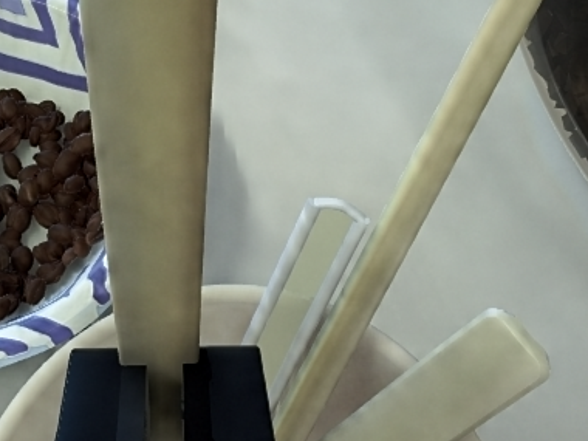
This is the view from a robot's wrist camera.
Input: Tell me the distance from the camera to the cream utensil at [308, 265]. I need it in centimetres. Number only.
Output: 14.1
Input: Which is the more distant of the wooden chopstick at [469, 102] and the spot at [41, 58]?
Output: spot at [41, 58]
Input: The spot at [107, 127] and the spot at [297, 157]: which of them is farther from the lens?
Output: spot at [297, 157]
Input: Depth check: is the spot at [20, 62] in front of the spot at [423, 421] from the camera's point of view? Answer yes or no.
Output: No
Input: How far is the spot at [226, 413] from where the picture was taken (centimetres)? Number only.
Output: 6.8
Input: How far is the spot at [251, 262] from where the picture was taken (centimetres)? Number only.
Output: 28.1
